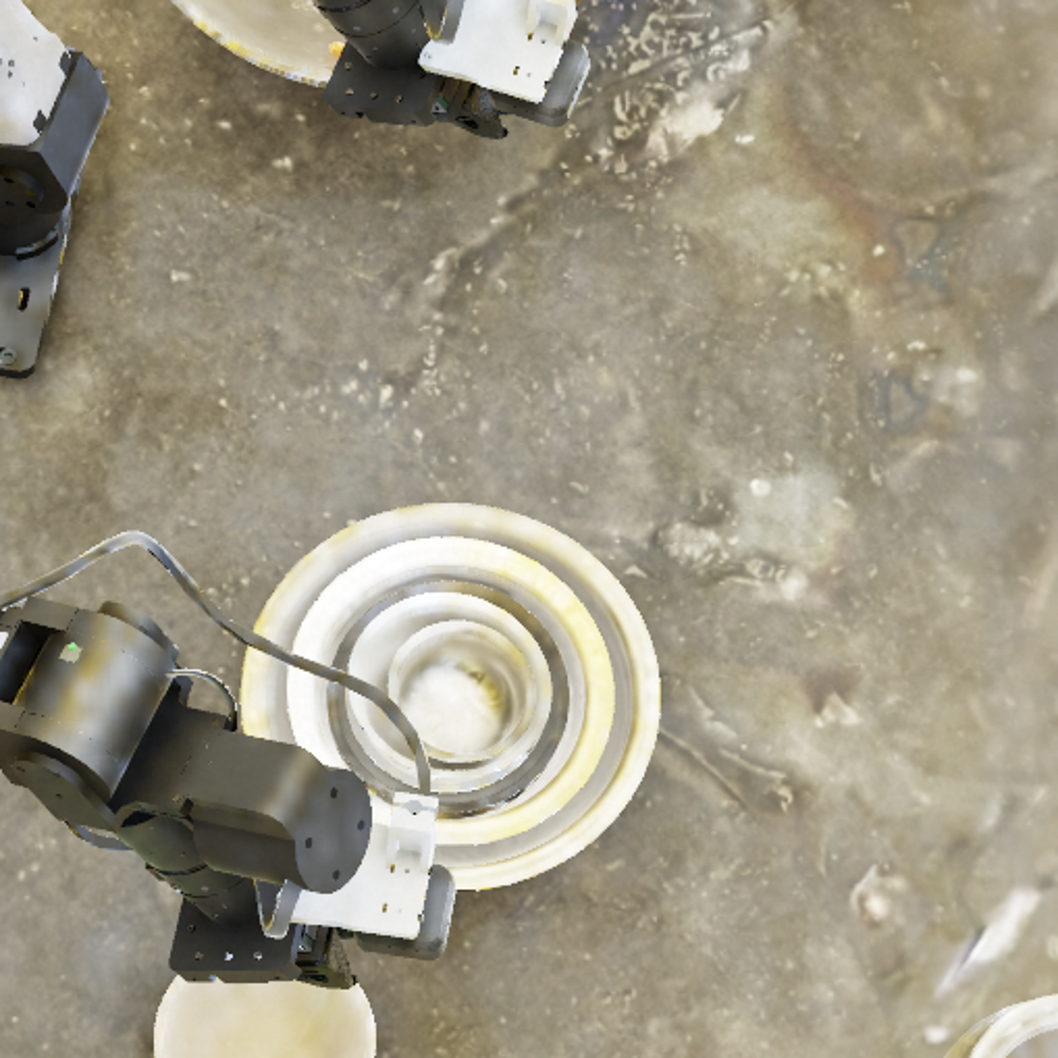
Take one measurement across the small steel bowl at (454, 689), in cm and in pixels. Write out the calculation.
Physical span: about 8.2 cm
Edge pixels: (424, 629), (506, 749)
Apparent span = sqrt((506 - 424)^2 + (749 - 629)^2) = 145 px
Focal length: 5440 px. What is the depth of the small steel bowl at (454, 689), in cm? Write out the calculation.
Depth = focal length * physical span / apparent span = 5440 * 8.2 / 145 = 307.6 cm
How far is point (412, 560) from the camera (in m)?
2.935
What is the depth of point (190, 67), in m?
3.129
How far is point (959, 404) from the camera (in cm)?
305.6
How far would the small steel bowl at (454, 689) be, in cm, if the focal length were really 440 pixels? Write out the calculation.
Depth = focal length * physical span / apparent span = 440 * 8.2 / 145 = 24.9 cm
